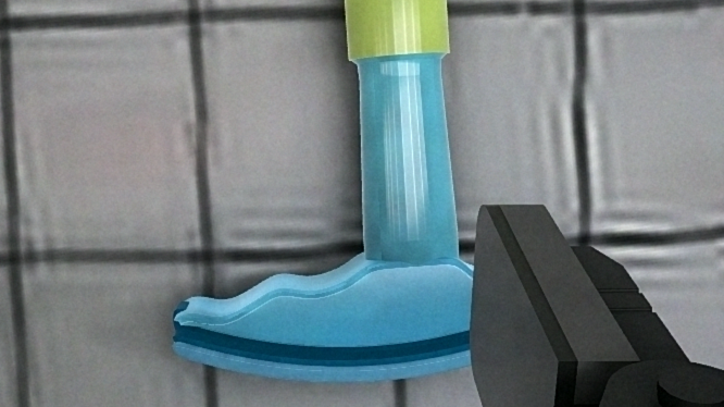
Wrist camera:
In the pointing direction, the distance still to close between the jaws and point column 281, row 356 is 6 centimetres.
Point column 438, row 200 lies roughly 8 centimetres from the fingertips.
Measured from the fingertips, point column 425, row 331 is 8 centimetres away.
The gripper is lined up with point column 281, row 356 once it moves 0 centimetres right and 4 centimetres down.
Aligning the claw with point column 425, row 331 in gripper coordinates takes 3 centimetres right and 4 centimetres down.
